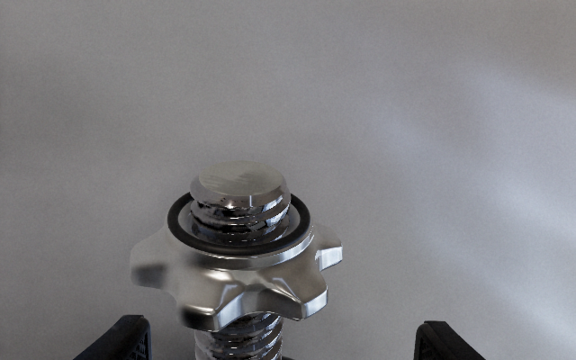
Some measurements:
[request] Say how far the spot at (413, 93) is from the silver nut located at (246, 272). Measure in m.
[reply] It's about 0.117 m.
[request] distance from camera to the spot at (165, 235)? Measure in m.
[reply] 0.130 m or so.
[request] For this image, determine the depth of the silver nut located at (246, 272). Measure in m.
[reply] Roughly 0.119 m from the viewpoint.
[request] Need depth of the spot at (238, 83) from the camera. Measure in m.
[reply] Roughly 0.170 m from the viewpoint.
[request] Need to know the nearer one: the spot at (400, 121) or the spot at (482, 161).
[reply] The closer one is the spot at (400, 121).
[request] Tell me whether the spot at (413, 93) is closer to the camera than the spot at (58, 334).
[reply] no
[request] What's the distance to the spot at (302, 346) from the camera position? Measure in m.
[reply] I'd say 0.235 m.
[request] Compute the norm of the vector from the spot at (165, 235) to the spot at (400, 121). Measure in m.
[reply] Somewhere around 0.113 m.
